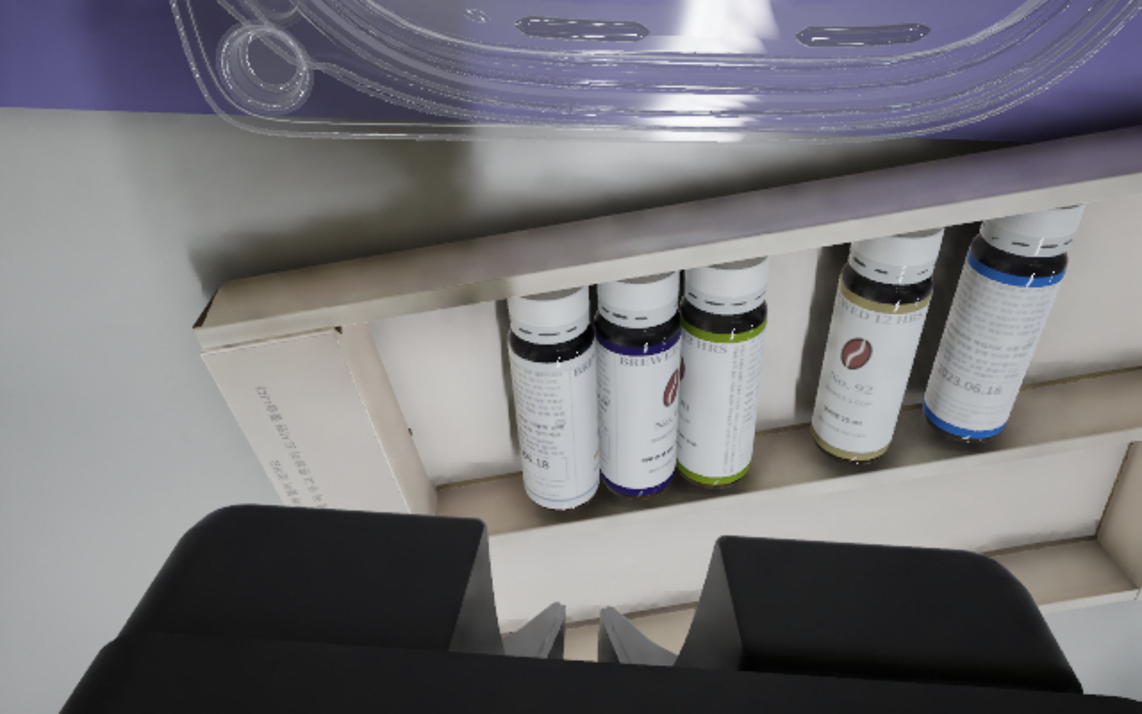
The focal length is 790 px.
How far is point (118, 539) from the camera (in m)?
0.269
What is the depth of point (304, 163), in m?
0.196
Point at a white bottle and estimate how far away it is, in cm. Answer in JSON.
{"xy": [570, 373], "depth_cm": 20.9}
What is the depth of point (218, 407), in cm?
23.9
